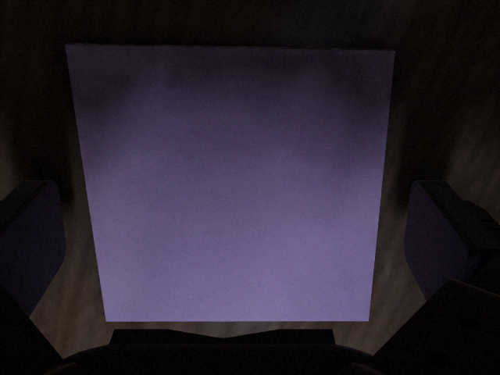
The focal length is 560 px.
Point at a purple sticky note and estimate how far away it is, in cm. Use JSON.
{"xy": [167, 167], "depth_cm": 14.4}
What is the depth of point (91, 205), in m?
0.147
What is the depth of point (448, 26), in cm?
13.4
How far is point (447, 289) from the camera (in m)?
0.076
